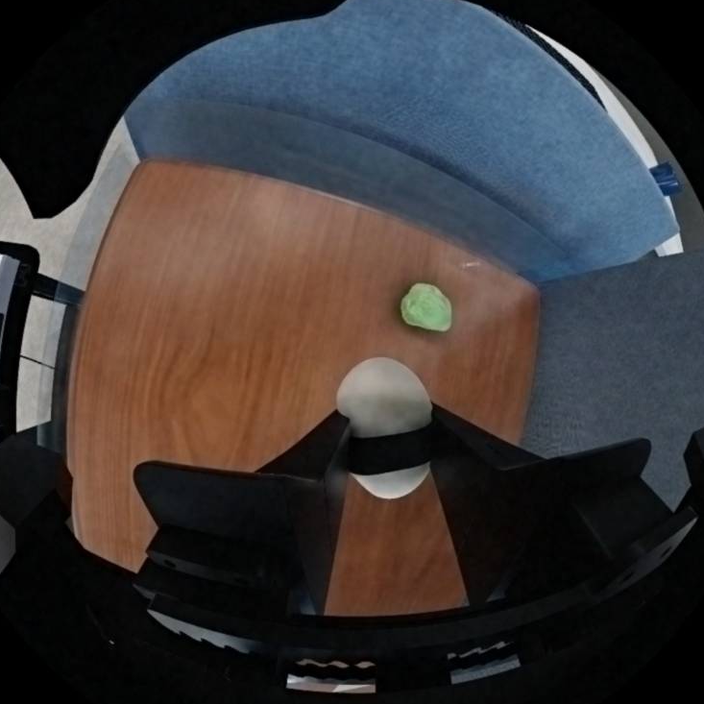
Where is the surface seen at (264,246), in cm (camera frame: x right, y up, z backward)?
(-5.9, 7.2, -18.7)

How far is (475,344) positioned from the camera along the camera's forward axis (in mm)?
238

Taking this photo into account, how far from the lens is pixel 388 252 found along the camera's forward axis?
0.21 meters

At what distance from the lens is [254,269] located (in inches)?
7.26

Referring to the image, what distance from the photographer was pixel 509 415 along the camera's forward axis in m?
0.25

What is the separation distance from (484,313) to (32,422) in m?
1.27

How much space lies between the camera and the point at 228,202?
0.585 feet

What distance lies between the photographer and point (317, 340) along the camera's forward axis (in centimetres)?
19.7

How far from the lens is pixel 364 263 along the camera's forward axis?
0.21 meters

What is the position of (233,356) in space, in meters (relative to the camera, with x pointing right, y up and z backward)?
(-0.076, -0.003, -0.180)

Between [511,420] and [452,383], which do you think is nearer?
[452,383]

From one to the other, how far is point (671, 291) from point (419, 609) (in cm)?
38.1

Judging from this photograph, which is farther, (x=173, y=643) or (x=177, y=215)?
(x=177, y=215)

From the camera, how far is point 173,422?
16.6cm

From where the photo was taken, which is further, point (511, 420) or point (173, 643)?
point (511, 420)

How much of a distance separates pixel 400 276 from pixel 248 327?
0.12 m

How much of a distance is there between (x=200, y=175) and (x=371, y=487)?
22.6cm
